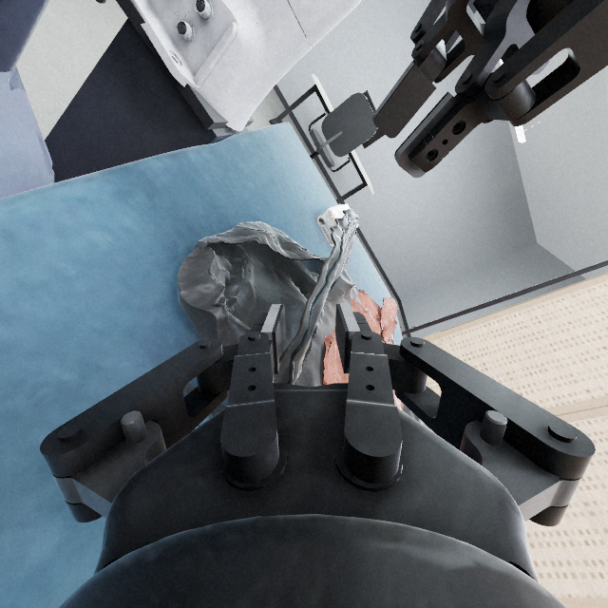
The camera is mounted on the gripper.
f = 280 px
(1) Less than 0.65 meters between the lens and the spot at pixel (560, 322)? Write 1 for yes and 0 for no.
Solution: 0
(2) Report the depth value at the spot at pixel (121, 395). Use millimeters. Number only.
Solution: 83
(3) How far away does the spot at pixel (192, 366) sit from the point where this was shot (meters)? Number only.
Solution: 0.097
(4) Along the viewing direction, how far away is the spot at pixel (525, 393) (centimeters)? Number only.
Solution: 103.6
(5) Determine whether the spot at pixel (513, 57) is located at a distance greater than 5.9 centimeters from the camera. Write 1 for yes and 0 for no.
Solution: 1
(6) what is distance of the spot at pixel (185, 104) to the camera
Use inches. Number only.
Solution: 13.6
